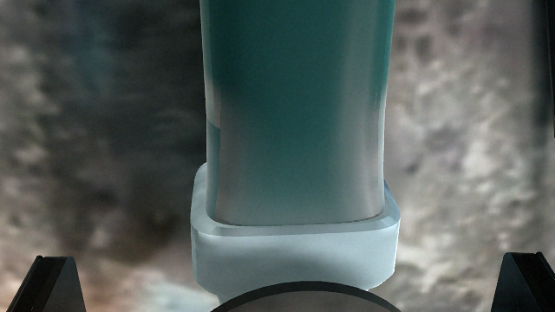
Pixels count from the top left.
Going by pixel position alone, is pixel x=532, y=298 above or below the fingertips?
Below
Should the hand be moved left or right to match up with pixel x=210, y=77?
Left
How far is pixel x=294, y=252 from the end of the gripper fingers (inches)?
1.5 in
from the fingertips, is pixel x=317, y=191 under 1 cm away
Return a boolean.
False
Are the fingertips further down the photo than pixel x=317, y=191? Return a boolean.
True
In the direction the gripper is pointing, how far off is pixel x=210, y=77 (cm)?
3.8 cm
